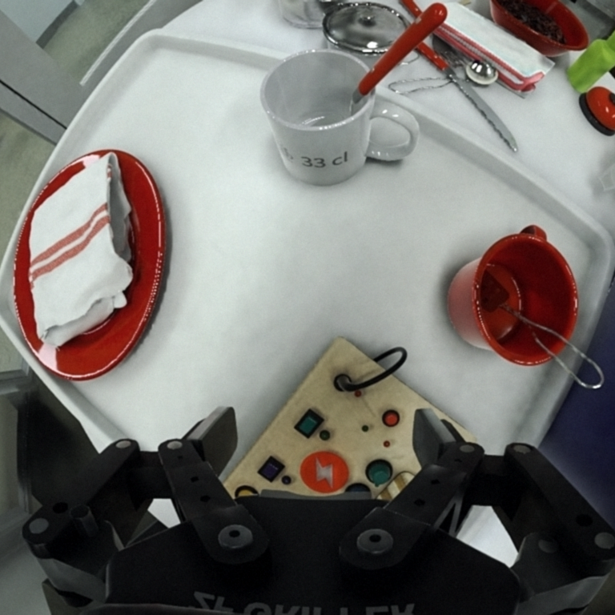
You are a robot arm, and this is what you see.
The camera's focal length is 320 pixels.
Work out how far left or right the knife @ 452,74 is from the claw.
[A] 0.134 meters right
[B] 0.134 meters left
[A]
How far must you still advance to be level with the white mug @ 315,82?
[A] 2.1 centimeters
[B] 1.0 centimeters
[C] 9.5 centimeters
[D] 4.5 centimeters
[C]
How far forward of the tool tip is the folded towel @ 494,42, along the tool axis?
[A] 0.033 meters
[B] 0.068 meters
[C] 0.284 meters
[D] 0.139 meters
[D]
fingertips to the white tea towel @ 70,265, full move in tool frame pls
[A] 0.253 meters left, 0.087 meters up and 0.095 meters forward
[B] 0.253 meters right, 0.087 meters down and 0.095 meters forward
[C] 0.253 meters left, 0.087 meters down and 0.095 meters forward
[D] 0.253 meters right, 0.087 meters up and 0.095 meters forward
[A]
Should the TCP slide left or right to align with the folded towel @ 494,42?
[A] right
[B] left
[A]
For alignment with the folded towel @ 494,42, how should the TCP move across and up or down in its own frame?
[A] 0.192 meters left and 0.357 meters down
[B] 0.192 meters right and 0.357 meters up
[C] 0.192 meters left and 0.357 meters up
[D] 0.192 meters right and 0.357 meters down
[B]
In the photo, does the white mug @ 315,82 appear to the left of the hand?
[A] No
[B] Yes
[B]
